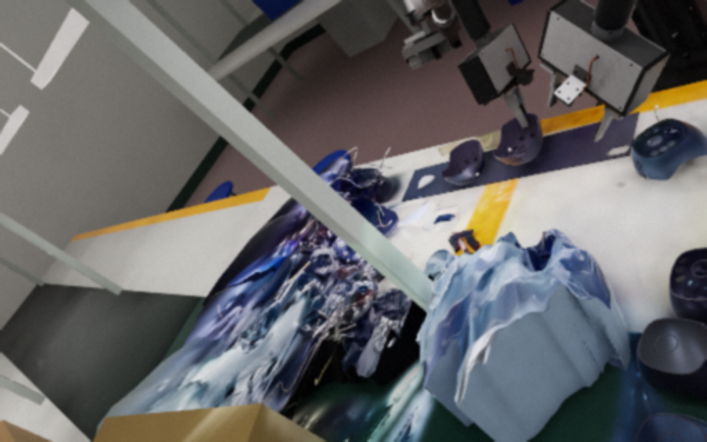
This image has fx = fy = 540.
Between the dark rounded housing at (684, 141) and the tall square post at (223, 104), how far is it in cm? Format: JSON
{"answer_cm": 64.2}

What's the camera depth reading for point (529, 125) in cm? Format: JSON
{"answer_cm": 103.8}

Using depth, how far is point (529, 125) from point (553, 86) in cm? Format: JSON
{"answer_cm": 23.6}

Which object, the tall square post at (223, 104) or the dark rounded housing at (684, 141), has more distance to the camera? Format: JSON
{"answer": "dark rounded housing"}

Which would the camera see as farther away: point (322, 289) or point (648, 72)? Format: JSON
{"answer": "point (322, 289)"}

